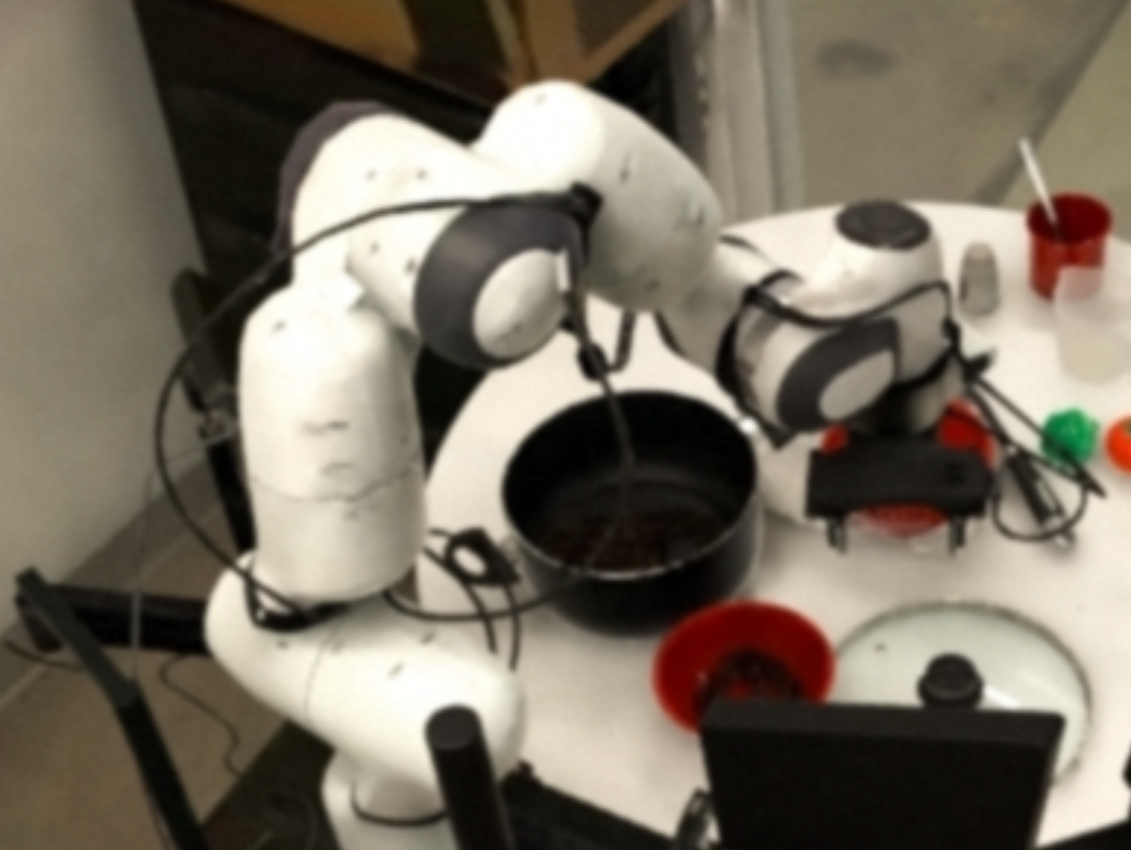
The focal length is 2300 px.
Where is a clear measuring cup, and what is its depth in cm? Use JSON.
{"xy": [1088, 318], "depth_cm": 233.3}
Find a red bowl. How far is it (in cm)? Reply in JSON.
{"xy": [698, 634], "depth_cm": 210.7}
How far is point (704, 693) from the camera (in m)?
2.102
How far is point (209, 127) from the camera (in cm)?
273.4
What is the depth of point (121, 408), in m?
3.178
